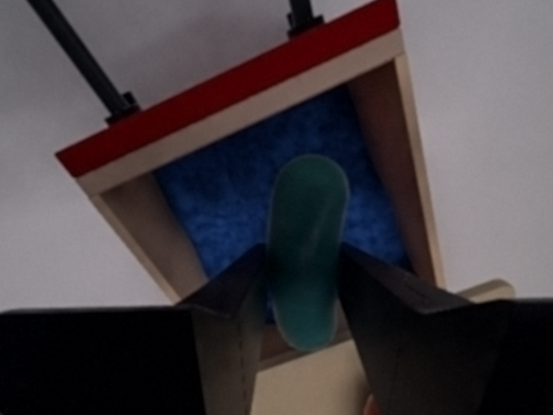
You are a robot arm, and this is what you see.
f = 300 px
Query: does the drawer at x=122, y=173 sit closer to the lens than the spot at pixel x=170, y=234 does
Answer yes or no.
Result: Yes
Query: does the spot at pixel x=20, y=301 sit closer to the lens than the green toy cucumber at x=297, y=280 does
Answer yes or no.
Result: No
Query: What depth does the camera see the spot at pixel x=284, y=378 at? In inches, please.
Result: 5 in
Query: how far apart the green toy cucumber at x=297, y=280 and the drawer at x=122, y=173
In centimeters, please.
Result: 6 cm
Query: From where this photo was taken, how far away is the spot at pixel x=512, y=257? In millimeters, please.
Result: 257 mm
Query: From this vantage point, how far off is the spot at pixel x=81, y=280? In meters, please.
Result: 0.22 m
